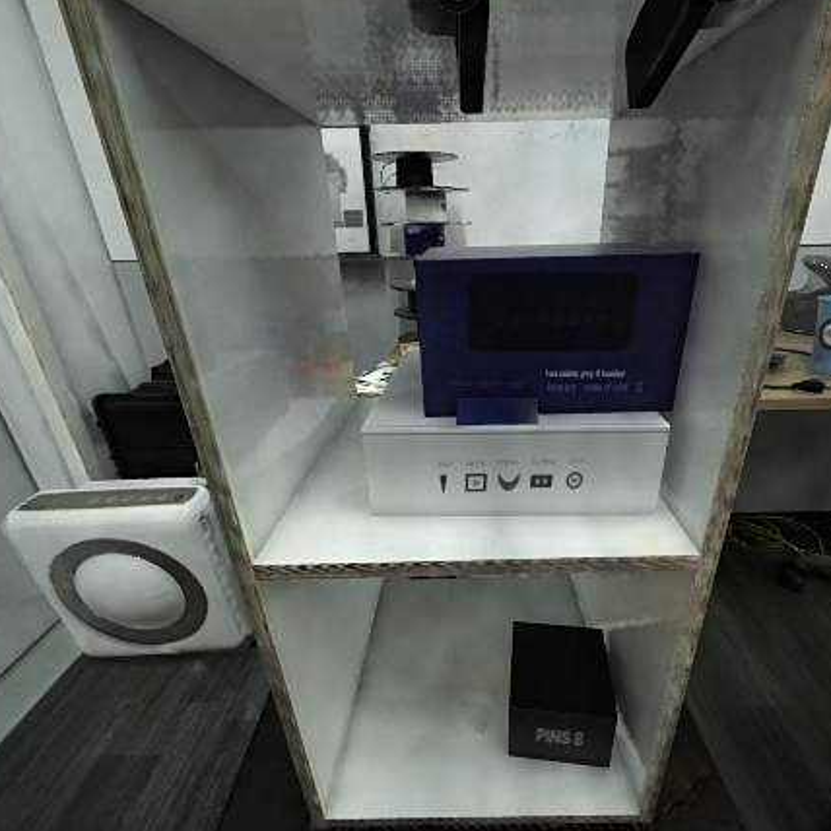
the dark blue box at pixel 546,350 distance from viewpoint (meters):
0.29
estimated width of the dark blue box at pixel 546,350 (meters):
0.18
